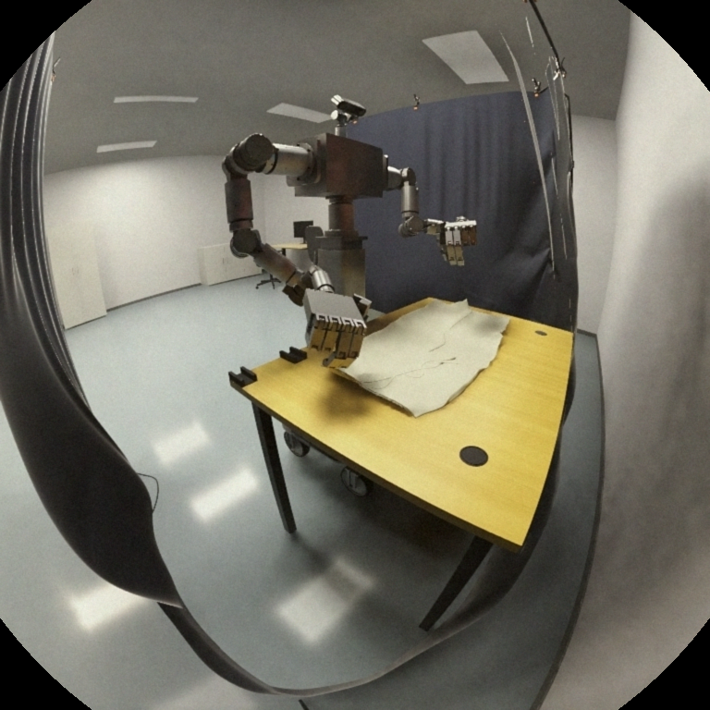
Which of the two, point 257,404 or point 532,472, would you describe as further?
point 257,404

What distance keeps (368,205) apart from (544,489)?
2.179 m

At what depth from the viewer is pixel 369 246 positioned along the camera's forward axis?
2.281 meters

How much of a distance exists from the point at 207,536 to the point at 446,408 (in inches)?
45.18

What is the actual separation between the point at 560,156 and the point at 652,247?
2.765 feet

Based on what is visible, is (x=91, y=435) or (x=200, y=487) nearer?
(x=91, y=435)

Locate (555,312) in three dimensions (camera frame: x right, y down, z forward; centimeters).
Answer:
(98.7, -20.7, 126.9)

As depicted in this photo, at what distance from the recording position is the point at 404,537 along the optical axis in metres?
1.107

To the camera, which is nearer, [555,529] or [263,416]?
[263,416]

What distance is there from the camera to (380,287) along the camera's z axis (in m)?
2.303

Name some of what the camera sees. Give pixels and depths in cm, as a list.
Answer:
- wrinkled cloth (436, 359): 90.8 cm

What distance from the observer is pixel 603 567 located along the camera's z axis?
2.158ft

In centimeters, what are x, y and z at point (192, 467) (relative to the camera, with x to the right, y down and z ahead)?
(-89.1, 61.7, 143.2)

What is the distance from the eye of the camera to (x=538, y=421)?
2.016 ft

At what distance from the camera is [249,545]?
1.045 metres

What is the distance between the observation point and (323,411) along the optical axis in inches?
26.62

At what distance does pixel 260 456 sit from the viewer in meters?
1.558

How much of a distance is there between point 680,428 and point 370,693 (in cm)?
127.1
